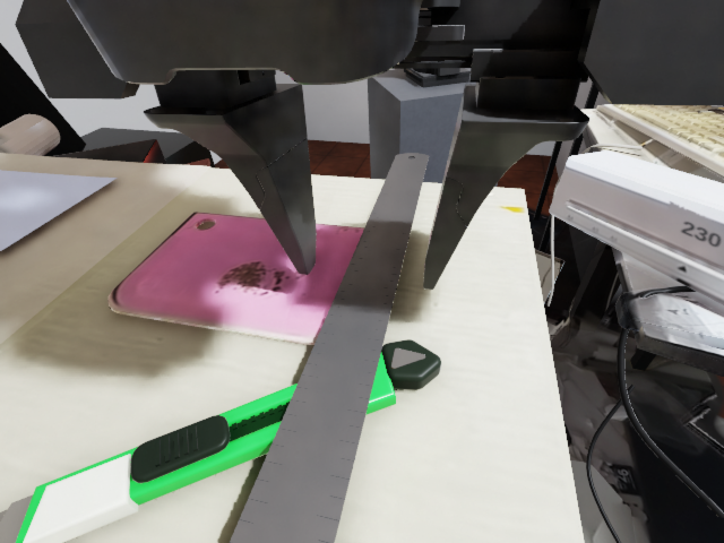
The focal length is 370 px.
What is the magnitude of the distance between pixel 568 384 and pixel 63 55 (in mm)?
1198

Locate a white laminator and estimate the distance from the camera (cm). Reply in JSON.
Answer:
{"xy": [686, 233], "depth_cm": 31.0}

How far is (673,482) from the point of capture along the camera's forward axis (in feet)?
2.740

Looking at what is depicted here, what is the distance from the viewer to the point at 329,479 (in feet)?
0.336

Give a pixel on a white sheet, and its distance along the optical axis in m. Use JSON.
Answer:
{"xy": [25, 212], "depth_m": 0.243}

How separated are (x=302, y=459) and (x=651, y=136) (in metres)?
0.656

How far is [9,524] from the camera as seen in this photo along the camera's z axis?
101mm

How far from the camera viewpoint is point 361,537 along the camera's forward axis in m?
0.101

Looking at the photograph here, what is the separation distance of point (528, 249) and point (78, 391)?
8.18 inches

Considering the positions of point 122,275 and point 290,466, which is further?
point 122,275

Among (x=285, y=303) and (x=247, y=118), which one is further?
(x=285, y=303)

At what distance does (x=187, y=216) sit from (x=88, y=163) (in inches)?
5.68

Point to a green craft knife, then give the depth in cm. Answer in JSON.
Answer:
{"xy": [83, 513], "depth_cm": 10.0}

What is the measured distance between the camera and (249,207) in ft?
0.785

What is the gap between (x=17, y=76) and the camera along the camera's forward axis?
1.092 meters

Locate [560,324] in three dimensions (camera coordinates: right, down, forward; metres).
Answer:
(0.639, 0.169, 1.197)

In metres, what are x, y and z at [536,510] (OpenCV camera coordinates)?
(0.049, 0.067, 0.103)

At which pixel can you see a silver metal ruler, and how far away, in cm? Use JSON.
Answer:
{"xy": [341, 384], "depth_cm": 12.7}

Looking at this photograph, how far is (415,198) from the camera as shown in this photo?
0.231m

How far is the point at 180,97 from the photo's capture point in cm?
11.1

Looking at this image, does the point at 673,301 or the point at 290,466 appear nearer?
the point at 290,466
